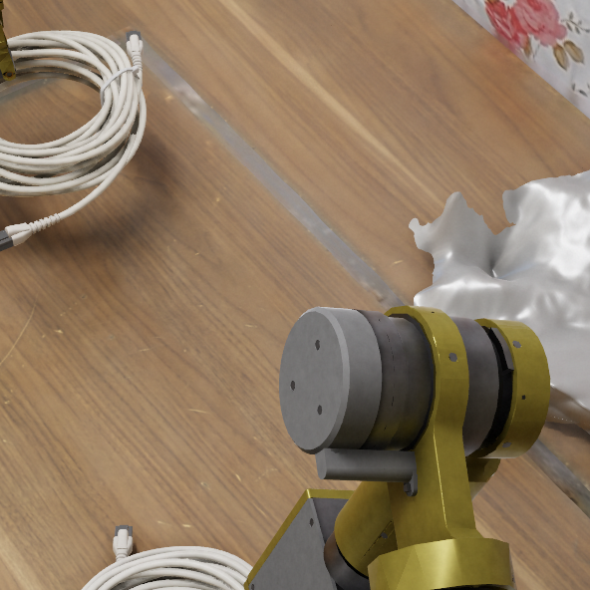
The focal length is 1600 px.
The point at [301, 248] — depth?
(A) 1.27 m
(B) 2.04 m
A
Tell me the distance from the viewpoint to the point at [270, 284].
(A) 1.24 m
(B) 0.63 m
A
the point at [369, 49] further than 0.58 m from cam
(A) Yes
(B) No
A
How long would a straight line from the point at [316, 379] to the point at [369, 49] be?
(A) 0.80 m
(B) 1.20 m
A
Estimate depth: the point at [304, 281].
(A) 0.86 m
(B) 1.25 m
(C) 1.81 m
B
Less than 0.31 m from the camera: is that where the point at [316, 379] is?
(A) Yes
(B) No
B
